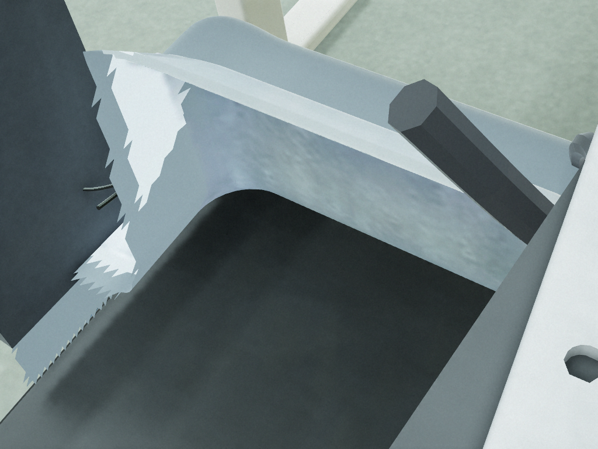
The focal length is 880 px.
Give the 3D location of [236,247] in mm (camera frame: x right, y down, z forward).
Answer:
(-62, 22, 876)

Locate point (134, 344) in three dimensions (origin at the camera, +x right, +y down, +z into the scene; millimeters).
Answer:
(-153, 112, 823)

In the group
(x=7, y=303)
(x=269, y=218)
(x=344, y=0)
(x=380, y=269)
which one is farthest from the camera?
(x=344, y=0)

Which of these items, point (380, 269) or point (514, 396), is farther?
point (380, 269)

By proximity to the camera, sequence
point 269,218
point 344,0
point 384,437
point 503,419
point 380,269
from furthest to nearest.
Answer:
point 344,0, point 269,218, point 380,269, point 384,437, point 503,419

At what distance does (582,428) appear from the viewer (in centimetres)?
12.2

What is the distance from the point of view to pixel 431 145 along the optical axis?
22.3 cm

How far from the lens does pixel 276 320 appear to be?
0.818m

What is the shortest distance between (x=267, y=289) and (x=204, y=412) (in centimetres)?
13.4

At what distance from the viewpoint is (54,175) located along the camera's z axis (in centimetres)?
55.0

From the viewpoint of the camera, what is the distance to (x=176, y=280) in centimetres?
86.1

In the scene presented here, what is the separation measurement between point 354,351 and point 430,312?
0.256ft

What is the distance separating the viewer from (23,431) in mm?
784

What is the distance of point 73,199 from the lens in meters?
0.574

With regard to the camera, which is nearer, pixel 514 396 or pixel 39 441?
pixel 514 396

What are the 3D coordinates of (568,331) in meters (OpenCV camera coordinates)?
(0.040, 0.016, 0.131)

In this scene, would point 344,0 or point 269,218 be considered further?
point 344,0

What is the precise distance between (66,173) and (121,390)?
0.298m

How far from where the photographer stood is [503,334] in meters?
0.136

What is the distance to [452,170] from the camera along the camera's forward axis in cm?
23.2

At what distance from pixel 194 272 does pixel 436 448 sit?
0.748m

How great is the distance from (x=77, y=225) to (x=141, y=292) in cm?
27.8

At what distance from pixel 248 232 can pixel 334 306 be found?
0.126 m
